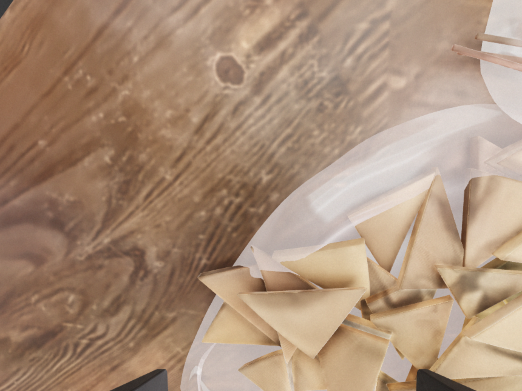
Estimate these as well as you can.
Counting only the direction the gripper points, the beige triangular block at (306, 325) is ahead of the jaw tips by 51 millimeters.
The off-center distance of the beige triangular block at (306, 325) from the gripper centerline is 8 millimeters to the right.
